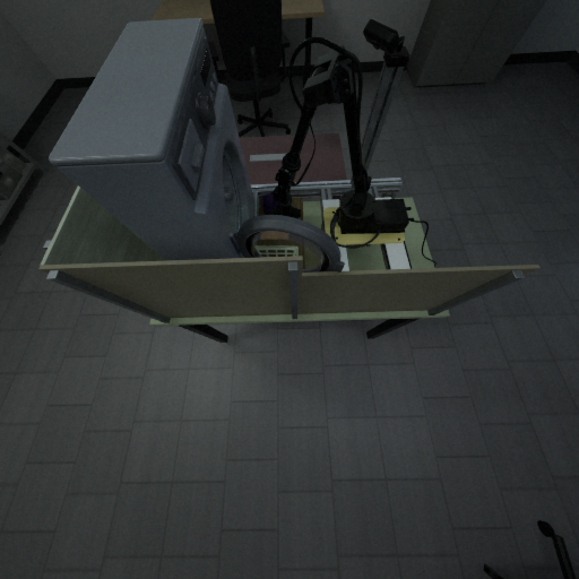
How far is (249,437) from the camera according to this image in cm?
126.7

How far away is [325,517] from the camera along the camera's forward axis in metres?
1.121

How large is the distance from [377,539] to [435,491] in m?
0.405

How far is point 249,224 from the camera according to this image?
40.4 cm

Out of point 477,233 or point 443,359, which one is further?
point 477,233

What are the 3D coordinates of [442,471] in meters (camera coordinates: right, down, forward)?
(0.868, 1.029, 1.178)

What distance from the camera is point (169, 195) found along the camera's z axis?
300mm

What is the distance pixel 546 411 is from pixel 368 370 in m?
1.072

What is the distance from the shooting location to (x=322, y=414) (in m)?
1.299

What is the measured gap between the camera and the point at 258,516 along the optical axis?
113.1 centimetres

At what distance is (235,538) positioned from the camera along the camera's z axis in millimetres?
1101

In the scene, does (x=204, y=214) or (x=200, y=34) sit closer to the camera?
(x=204, y=214)

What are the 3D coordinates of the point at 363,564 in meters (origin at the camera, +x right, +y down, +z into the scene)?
(0.374, 1.391, 1.050)

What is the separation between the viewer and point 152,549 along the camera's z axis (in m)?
1.096

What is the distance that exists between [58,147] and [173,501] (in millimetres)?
1680

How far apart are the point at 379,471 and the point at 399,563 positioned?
14.77 inches

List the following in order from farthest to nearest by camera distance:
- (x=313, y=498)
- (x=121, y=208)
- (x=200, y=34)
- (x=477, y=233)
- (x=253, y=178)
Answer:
(x=477, y=233) → (x=313, y=498) → (x=253, y=178) → (x=200, y=34) → (x=121, y=208)
